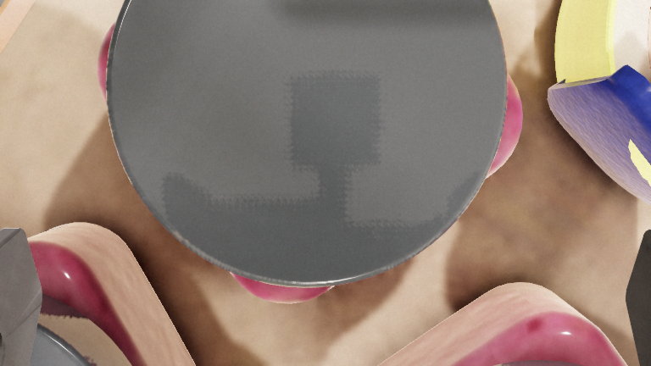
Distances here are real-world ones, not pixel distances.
range pixel (91,249) to pixel (395,283) - 9 centimetres
pixel (227,115) z-depth - 16 centimetres
pixel (269,279) vs pixel (91,249) nearer camera - pixel (269,279)
measured depth of pixel (395,283) - 24 centimetres
pixel (311,118) depth estimate - 16 centimetres
camera-to-pixel (298,226) distance - 17 centimetres
